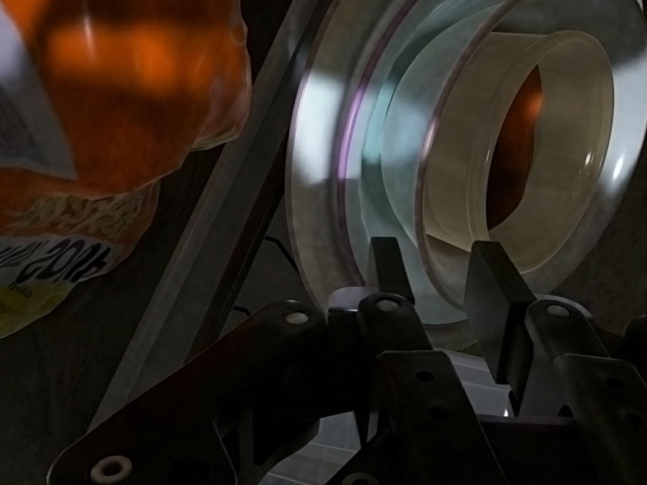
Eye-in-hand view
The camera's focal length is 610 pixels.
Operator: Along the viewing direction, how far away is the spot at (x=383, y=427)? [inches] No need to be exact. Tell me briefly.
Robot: Around 4 inches.
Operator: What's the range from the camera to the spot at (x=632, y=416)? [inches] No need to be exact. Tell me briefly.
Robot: Somewhere near 4 inches.
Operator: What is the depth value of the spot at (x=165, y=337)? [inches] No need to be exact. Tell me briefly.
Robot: Approximately 12 inches.
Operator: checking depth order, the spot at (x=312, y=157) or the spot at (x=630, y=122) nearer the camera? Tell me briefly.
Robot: Going with the spot at (x=312, y=157).
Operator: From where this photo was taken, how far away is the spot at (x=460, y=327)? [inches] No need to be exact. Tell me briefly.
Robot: Close to 13 inches.
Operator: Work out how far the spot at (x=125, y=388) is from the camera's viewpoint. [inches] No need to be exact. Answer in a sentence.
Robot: It's roughly 11 inches from the lens.
